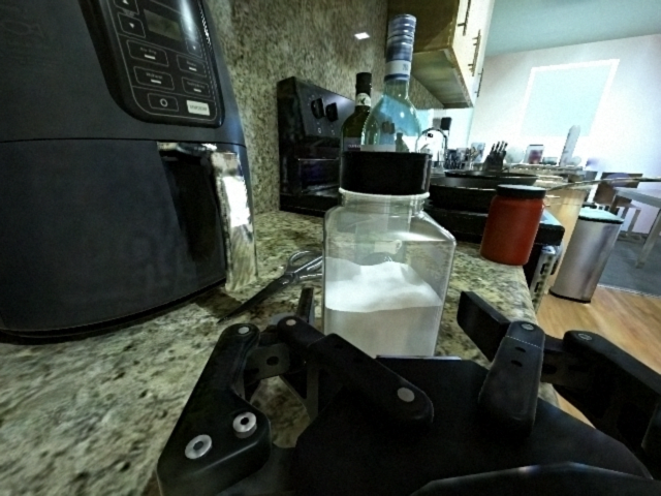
Is the air fryer near (x=148, y=208) in excess of 50 centimetres from the lens? Yes or no?
Answer:
no
How far back from the lens is the utensil near (x=291, y=275)? Measure in centimeters. Use a full sentence.
Answer:
The z-distance from the camera to the utensil near (x=291, y=275) is 35 centimetres.
Is the spot at pixel (x=474, y=433) more than 4 centimetres from where the picture was taken? Yes or no?
Answer:
yes
How do the spot at pixel (x=133, y=173) and the spot at pixel (x=113, y=458) compare, which is closer to the camera? Use a full sentence.
Answer:
Between the spot at pixel (x=133, y=173) and the spot at pixel (x=113, y=458), the one that comes first in depth is the spot at pixel (x=113, y=458).
Estimate how far from the lens the spot at pixel (x=197, y=0) is. Measure in centimeters. Use a full sentence.
Answer:
The spot at pixel (x=197, y=0) is at a depth of 24 centimetres.
Estimate the camera's range to the spot at pixel (x=536, y=199). Measure in centimeters. Use a full sentence.
Answer:
From the lens, the spot at pixel (x=536, y=199) is about 39 centimetres away.
Estimate the camera's range to the spot at pixel (x=68, y=171). Measure in centimeters. Use a full sentence.
Answer:
The camera sees the spot at pixel (x=68, y=171) at a depth of 19 centimetres.
What distance is there between the air fryer near (x=148, y=208) and the utensil near (x=291, y=275)? Measure in centimeters. Use a full sentence.
Answer:
The air fryer near (x=148, y=208) and the utensil near (x=291, y=275) sit about 18 centimetres from each other.
